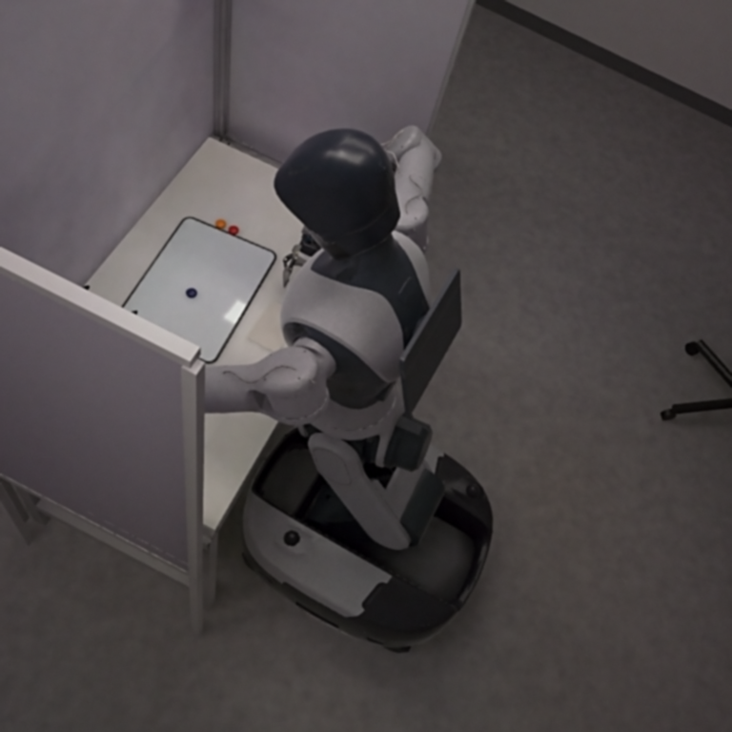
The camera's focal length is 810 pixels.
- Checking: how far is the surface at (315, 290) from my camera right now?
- Approximately 155 cm.
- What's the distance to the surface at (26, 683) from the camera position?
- Looks like 233 cm.
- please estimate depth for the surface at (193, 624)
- The depth is 236 cm.
